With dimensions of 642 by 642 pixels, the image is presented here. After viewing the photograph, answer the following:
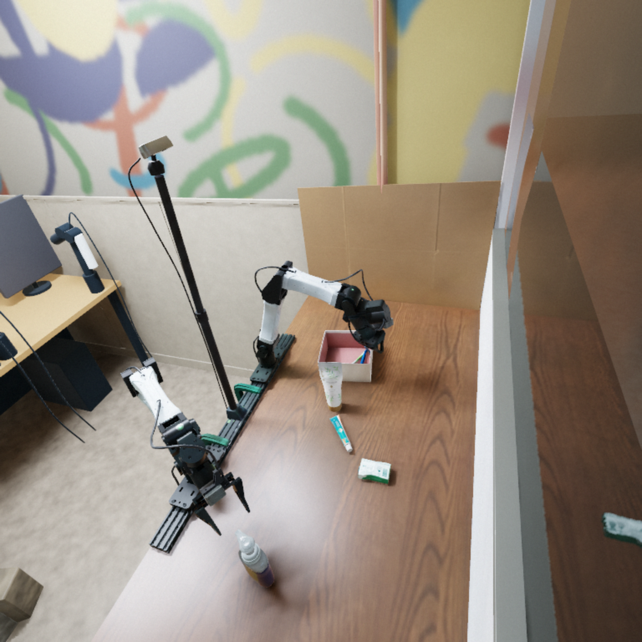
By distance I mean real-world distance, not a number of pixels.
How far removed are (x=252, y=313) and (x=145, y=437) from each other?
96.2 centimetres

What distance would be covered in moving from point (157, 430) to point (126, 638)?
5.048 feet

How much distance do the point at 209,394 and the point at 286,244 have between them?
46.85 inches

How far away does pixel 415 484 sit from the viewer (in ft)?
3.70

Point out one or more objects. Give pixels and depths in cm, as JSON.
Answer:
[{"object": "squeeze tube", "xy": [328, 371], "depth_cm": 128.0}, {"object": "pump bottle", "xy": [262, 565], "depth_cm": 90.5}]

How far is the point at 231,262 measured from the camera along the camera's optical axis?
2074 millimetres

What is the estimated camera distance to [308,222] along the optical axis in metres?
1.77

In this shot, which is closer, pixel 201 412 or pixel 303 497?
pixel 303 497

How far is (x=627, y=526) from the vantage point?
0.29 meters

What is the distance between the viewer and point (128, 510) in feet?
6.43

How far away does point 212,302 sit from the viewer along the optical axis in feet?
7.56

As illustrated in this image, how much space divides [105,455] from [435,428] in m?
1.91

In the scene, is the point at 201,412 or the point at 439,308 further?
the point at 201,412

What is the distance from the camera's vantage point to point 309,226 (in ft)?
5.83

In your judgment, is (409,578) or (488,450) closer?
(488,450)

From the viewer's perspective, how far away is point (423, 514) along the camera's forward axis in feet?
3.47

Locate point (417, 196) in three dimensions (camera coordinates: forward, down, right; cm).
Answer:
(154.1, -48.2, 37.5)

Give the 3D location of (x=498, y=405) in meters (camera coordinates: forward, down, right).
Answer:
(0.844, 0.179, 0.378)
